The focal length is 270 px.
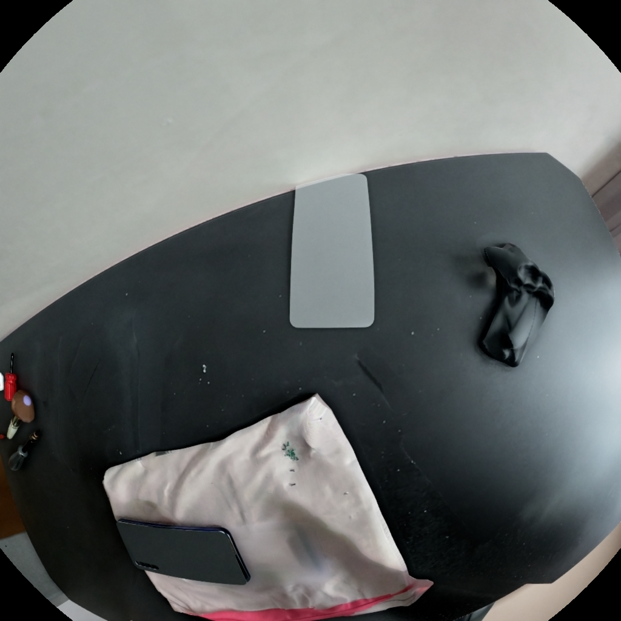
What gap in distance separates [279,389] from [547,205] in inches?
15.02

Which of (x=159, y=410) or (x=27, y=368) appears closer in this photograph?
(x=159, y=410)

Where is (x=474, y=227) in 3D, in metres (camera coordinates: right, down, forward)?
(0.168, -0.085, 0.231)

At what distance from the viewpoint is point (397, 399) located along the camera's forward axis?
0.207 metres

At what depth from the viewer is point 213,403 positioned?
0.727 feet

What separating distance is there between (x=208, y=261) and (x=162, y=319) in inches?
2.96

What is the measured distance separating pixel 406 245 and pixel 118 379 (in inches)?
12.94

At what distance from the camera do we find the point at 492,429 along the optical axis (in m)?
0.189

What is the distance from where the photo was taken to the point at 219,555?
172 mm

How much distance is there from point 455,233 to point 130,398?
373mm

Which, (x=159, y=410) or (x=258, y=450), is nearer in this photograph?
(x=258, y=450)

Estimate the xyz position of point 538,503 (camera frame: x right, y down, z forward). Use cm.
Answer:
(24.5, 20.7, 15.9)

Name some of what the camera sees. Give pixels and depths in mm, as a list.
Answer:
- crumpled cloth (523, 296): 201 mm
- folded pale pink cloth (286, 555): 178 mm
- white handled brush (25, 412): 222 mm
- light grey rectangular sheet (319, 302): 230 mm

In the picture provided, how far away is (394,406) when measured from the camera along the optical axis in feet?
0.676

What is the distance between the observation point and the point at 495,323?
202 mm

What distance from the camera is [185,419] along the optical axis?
22.1 cm

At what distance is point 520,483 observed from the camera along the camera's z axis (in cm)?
17.1
